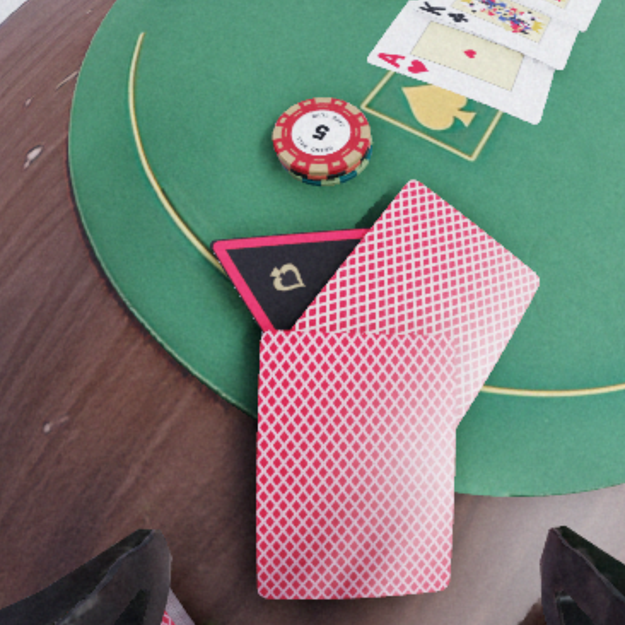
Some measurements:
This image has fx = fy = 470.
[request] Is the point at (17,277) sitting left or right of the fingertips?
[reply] Left
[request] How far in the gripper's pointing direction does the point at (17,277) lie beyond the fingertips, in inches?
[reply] 3.9 inches
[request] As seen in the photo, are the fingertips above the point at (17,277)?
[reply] No
